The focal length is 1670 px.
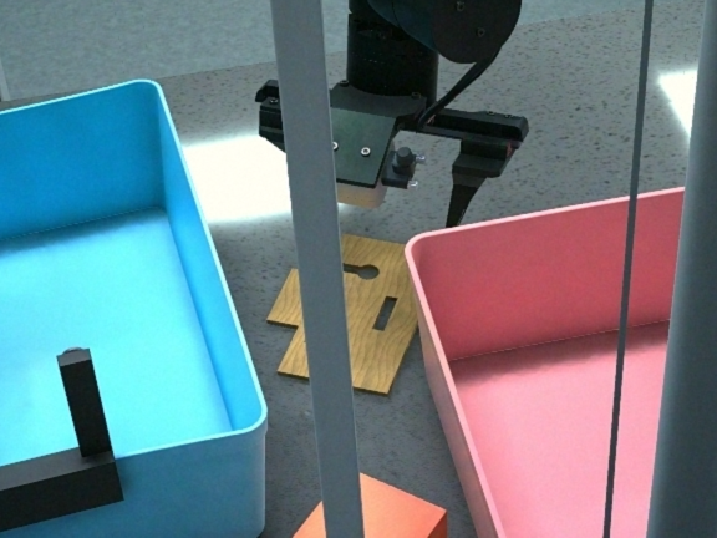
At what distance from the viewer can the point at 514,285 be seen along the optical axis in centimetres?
100.7

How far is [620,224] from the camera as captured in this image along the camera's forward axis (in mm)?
995

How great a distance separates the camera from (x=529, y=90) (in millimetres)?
1239

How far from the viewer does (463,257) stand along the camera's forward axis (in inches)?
38.80

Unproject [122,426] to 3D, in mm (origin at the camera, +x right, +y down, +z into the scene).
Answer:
(-143, 95, 1010)

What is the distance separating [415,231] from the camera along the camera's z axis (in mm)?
1131

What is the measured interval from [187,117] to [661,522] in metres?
0.788

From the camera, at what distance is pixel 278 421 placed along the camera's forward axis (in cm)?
101.2

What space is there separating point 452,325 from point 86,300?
24.7 centimetres

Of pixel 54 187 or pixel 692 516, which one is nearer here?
pixel 692 516

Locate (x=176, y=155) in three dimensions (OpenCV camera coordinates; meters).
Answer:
(-0.115, -0.072, 1.052)

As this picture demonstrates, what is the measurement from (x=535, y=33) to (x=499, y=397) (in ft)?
1.274

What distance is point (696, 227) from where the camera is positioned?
42.1 centimetres

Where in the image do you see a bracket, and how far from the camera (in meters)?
(39, 485), 0.845 meters

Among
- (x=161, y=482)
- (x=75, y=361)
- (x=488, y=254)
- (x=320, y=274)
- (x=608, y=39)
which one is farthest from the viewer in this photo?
(x=608, y=39)

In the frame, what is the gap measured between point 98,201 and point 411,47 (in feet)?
0.876

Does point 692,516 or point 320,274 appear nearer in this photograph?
point 320,274

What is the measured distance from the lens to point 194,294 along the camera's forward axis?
107.5cm
